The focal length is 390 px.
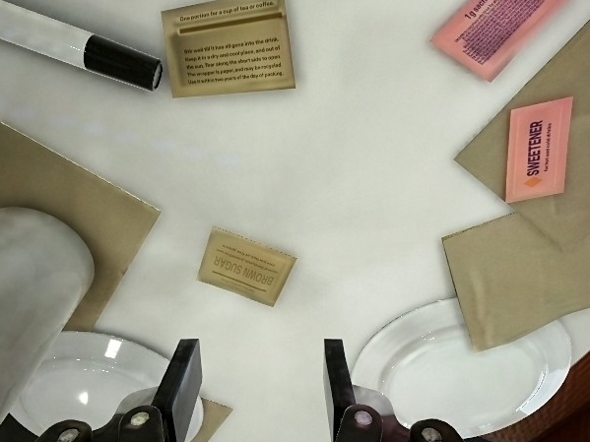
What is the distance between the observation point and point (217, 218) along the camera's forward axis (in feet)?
0.875

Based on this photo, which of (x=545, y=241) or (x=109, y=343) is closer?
(x=545, y=241)

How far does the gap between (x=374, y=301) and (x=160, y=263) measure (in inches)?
6.54

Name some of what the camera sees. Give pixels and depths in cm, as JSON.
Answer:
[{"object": "brown rectangular sheet", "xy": [584, 164], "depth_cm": 24.6}, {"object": "small brown packet", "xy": [229, 62], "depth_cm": 21.3}, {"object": "pink packet", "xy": [544, 176], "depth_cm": 24.6}, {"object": "white marker", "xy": [6, 25], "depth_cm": 19.0}]

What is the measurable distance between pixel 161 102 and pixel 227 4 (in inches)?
2.62

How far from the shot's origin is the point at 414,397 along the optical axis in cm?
34.5

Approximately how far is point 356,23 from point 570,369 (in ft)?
2.680

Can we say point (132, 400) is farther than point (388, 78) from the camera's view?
No

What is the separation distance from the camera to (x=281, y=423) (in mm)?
382

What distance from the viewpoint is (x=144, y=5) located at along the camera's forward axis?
20.3cm

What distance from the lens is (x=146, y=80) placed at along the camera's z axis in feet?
0.667

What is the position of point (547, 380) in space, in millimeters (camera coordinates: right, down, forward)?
(220, 139, 344)

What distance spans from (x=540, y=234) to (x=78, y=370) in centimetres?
37.2

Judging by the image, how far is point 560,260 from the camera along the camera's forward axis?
0.928 feet

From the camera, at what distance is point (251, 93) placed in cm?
22.6

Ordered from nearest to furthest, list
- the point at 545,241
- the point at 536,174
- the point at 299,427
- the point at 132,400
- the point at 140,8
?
the point at 132,400
the point at 140,8
the point at 536,174
the point at 545,241
the point at 299,427

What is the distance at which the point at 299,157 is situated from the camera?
0.246 metres

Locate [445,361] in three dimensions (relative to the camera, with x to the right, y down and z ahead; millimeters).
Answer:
(124, 116, 323)
